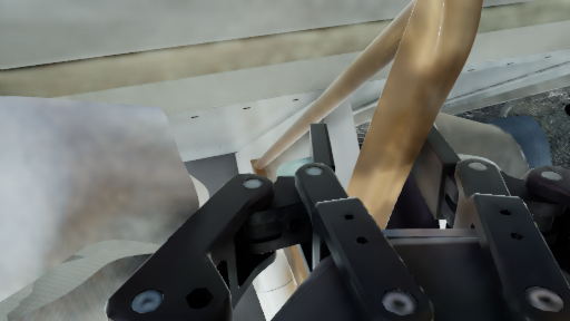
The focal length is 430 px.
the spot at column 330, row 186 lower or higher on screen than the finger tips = Lower.
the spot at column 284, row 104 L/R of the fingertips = Left.
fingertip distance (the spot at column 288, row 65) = 9.4 cm.
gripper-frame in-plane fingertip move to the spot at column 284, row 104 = Left by 3.4 cm, down by 2.3 cm.
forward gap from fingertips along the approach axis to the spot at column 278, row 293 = 9.0 cm.
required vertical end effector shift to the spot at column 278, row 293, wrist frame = Down by 17.0 cm.
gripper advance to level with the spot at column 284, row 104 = 11.1 cm.
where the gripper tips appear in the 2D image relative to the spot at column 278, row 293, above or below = Above.
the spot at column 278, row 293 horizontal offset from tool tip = Left by 3.8 cm.
